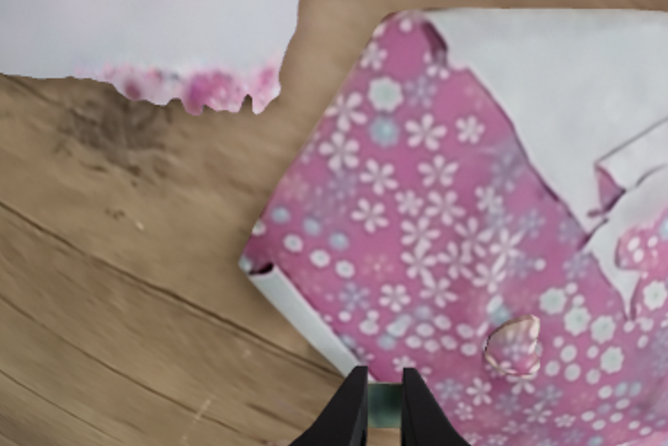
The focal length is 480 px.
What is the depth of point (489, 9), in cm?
10.6
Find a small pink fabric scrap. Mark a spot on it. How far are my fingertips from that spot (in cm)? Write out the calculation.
Where the fingertips would meet: at (385, 385), depth ≈ 11.6 cm
Small pink fabric scrap: at (514, 347), depth ≈ 14.8 cm
Ahead = object depth - fingertip depth = 14.8 - 11.6 = 3.2 cm
Right of the fingertips ≈ 4.0 cm
Down from the fingertips ≈ -0.3 cm
Distance = sqrt(ahead^2 + right^2 + down^2) = sqrt(3.2^2 + 4.0^2 + (-0.3)^2) = 5.1 cm
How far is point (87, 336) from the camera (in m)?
0.156
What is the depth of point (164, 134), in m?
0.121
